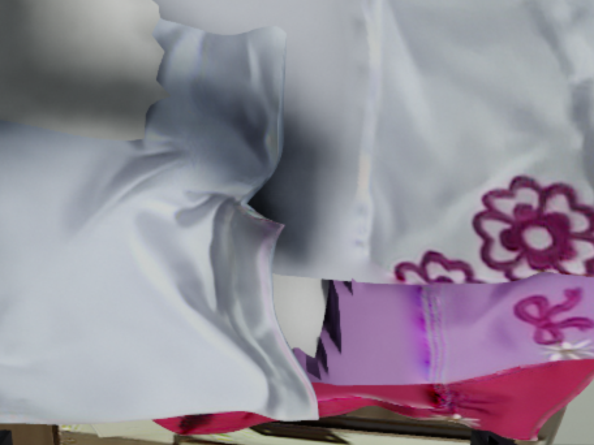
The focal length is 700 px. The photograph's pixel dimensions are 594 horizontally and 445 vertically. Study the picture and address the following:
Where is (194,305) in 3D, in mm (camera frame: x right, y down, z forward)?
(-36, 29, 240)

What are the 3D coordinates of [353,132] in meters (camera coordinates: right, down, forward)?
(0.016, -0.026, 0.206)

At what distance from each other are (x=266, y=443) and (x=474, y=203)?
21.6 centimetres

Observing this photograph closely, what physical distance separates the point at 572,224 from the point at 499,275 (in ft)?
0.093

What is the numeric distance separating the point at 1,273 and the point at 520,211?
0.161 m

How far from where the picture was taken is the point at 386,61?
0.187m

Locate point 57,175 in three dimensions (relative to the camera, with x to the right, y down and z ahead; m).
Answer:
(-0.073, -0.014, 0.210)

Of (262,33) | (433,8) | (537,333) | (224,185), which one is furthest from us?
(537,333)

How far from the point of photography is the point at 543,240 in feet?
0.643

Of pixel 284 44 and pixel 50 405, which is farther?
pixel 50 405

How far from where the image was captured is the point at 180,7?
0.186 metres

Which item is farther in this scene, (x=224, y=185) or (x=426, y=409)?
(x=426, y=409)

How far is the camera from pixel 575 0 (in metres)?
0.154

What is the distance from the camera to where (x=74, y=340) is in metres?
0.242

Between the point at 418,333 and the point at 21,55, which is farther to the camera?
the point at 418,333

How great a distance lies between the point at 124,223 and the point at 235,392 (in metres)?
0.090

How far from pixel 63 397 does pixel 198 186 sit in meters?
0.106

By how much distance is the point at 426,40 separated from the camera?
180 mm

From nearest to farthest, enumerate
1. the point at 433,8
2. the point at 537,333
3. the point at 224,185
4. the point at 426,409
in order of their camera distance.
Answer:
the point at 433,8, the point at 224,185, the point at 537,333, the point at 426,409

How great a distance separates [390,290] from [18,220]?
0.402 ft

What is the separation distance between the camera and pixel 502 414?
12.08 inches

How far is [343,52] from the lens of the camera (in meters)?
0.192

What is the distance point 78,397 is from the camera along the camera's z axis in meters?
0.260
